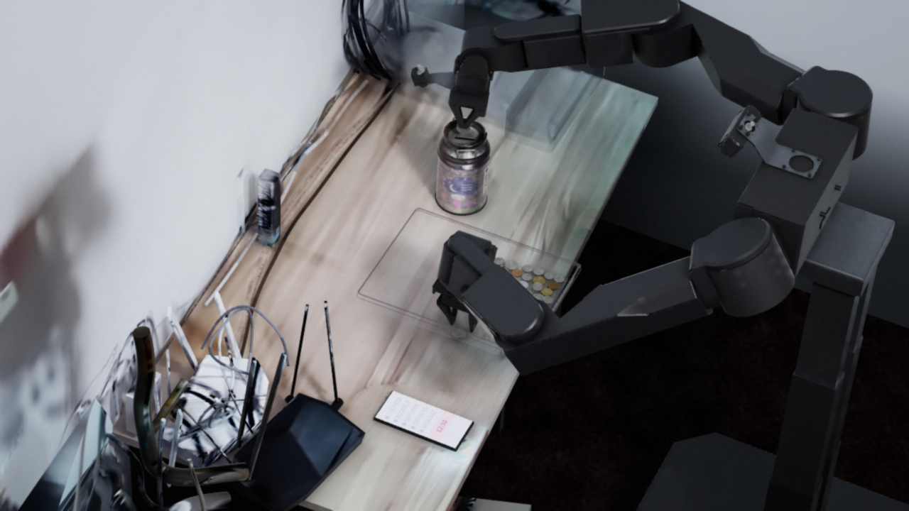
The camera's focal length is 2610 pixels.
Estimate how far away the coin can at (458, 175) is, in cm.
475.0
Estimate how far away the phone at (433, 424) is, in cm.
451.6
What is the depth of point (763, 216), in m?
4.008
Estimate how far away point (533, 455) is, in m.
5.296
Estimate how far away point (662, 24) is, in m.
4.381
